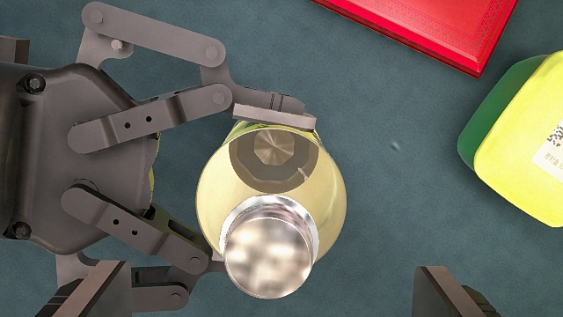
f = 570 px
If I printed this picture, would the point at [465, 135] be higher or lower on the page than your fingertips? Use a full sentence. The point at [465, 135] is higher in the picture.
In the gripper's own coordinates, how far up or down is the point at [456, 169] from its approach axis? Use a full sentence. The up/down move of the end effector in its own frame that lines it up with the point at [456, 169] is 1.3 centimetres down.
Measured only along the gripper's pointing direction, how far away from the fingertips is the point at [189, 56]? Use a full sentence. The fingertips would draw level with the point at [189, 56] after a forward move of 9.9 centimetres.
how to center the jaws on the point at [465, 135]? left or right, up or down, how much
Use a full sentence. In its own frame, the gripper should go toward the point at [465, 135] by 12.3 centimetres right and 1.3 centimetres up.
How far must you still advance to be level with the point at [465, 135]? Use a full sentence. The approach-axis offset between the TCP and the point at [465, 135] is 21.9 centimetres.
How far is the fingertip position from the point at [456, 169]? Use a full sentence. The point at [456, 169] is located 26.9 centimetres from the end effector's fingertips.
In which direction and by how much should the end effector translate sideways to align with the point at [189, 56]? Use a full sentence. Taken left-right from the claw, the point at [189, 56] is located 3.5 centimetres left.
